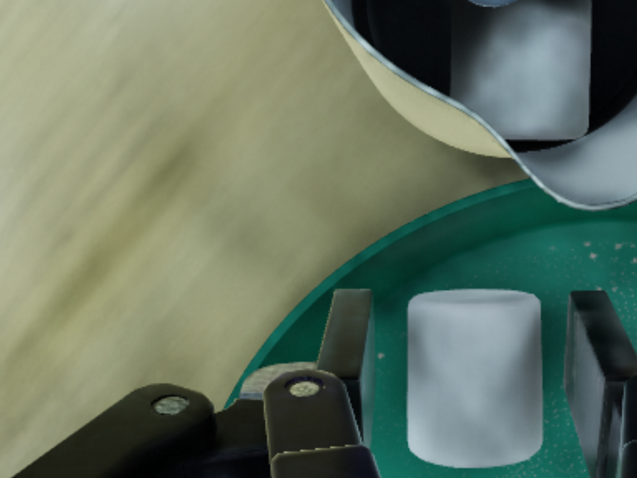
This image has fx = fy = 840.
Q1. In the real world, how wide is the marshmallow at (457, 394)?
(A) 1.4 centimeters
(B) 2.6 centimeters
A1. (B) 2.6 centimeters

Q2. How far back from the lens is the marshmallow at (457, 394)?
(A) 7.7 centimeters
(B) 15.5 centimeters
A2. (B) 15.5 centimeters

